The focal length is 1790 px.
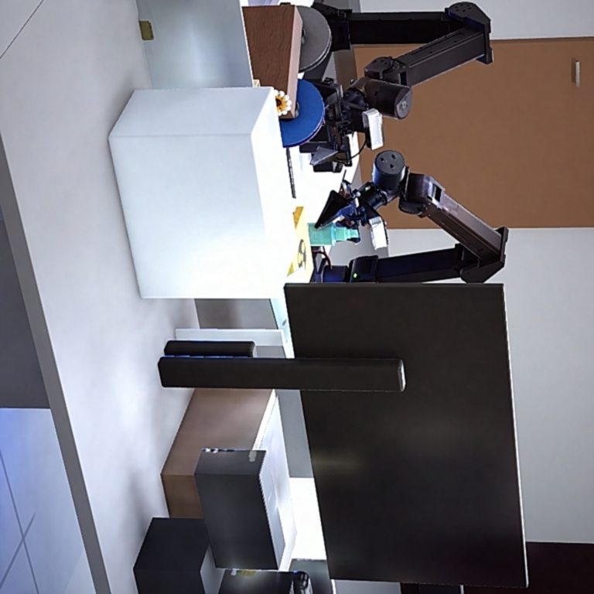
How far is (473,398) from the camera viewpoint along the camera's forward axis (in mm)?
2772

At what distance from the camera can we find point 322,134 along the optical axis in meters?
3.89

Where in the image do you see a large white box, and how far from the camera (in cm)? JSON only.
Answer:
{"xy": [199, 215], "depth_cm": 264.2}

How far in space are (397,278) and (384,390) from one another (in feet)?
3.46

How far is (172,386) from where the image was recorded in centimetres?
284.3

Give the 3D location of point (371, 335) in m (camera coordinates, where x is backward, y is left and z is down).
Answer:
(-2.743, -0.115, 0.059)

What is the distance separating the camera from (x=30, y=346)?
3.24 meters

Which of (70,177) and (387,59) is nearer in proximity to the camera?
(70,177)

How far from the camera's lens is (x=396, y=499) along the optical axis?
114.80 inches

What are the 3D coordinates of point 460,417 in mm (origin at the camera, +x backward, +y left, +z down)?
(-2797, -256, 188)

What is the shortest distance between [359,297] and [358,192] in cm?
82.4

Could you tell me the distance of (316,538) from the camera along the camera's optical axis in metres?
3.97

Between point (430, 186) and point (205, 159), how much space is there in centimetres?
103.4

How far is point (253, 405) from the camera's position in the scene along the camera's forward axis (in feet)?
9.75

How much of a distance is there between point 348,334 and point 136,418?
0.35 m

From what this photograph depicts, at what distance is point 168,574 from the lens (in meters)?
2.70

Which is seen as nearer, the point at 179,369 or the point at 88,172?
the point at 88,172

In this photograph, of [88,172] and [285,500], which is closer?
[88,172]
